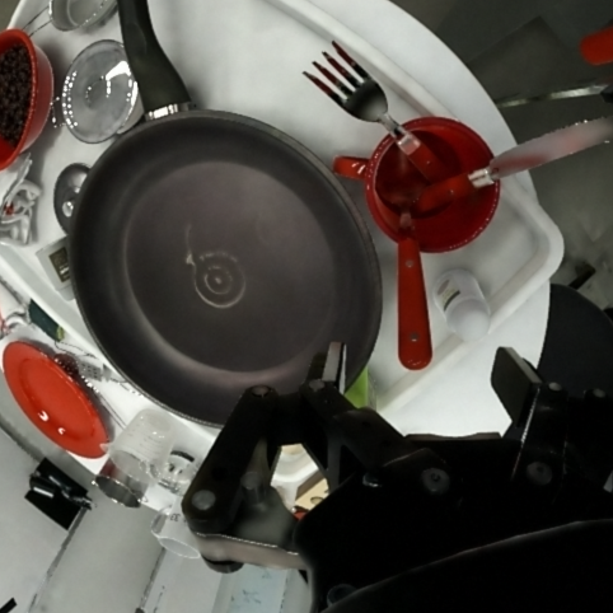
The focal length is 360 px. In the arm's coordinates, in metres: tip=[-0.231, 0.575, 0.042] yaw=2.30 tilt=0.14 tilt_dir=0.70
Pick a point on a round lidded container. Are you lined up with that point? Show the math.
Round lidded container: at (98, 99)
Going straight down, the gripper lands at: (415, 338)
Error right in the picture ~ -0.268 m
Error up in the picture ~ 0.152 m
Picture right, in the arm's axes = (cos(yaw), sin(yaw)) = (cos(2.30), sin(2.30)) = (-0.666, 0.746)
Picture up, in the arm's axes = (-sin(yaw), cos(yaw)) = (-0.746, -0.666)
Move = error right * picture right + error up * picture up = -0.268 * (-0.666, 0.746) + 0.152 * (-0.746, -0.666) = (0.065, -0.301) m
Goal = tip + move = (-0.231, 0.575) + (0.065, -0.301) = (-0.166, 0.274) m
Distance to move = sqrt(0.065**2 + (-0.301)**2) = 0.308 m
Lined up (within 0.02 m)? 0.308 >= 0.02, so no
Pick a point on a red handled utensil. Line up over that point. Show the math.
Red handled utensil: at (393, 177)
Going straight down, the gripper lands at: (415, 338)
Error right in the picture ~ -0.007 m
Error up in the picture ~ 0.068 m
Picture right, in the arm's axes = (cos(yaw), sin(yaw)) = (cos(2.30), sin(2.30)) = (-0.666, 0.746)
Picture up, in the arm's axes = (-sin(yaw), cos(yaw)) = (-0.746, -0.666)
Move = error right * picture right + error up * picture up = -0.007 * (-0.666, 0.746) + 0.068 * (-0.746, -0.666) = (-0.046, -0.051) m
Goal = tip + move = (-0.231, 0.575) + (-0.046, -0.051) = (-0.277, 0.524) m
Distance to move = sqrt((-0.046)**2 + (-0.051)**2) = 0.069 m
Lined up before moving (within 0.02 m)? 0.069 >= 0.02, so no
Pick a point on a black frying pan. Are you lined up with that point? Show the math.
Black frying pan: at (176, 285)
Going straight down, the gripper lands at: (415, 338)
Error right in the picture ~ -0.219 m
Error up in the picture ~ -0.043 m (measured in the arm's xy plane; from this camera angle, the point appears above the landing spot)
Picture right, in the arm's axes = (cos(yaw), sin(yaw)) = (cos(2.30), sin(2.30)) = (-0.666, 0.746)
Picture up, in the arm's axes = (-sin(yaw), cos(yaw)) = (-0.746, -0.666)
Move = error right * picture right + error up * picture up = -0.219 * (-0.666, 0.746) + (-0.043) * (-0.746, -0.666) = (0.178, -0.135) m
Goal = tip + move = (-0.231, 0.575) + (0.178, -0.135) = (-0.053, 0.440) m
Distance to move = sqrt(0.178**2 + (-0.135)**2) = 0.223 m
Lined up (within 0.02 m)? 0.223 >= 0.02, so no
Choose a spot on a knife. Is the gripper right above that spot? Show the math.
Knife: at (574, 134)
Going straight down, the gripper lands at: (415, 338)
Error right in the picture ~ 0.083 m
Error up in the picture ~ 0.116 m
Picture right, in the arm's axes = (cos(yaw), sin(yaw)) = (cos(2.30), sin(2.30)) = (-0.666, 0.746)
Picture up, in the arm's axes = (-sin(yaw), cos(yaw)) = (-0.746, -0.666)
Move = error right * picture right + error up * picture up = 0.083 * (-0.666, 0.746) + 0.116 * (-0.746, -0.666) = (-0.142, -0.015) m
Goal = tip + move = (-0.231, 0.575) + (-0.142, -0.015) = (-0.373, 0.560) m
Distance to move = sqrt((-0.142)**2 + (-0.015)**2) = 0.143 m
Lined up (within 0.02 m)? 0.143 >= 0.02, so no
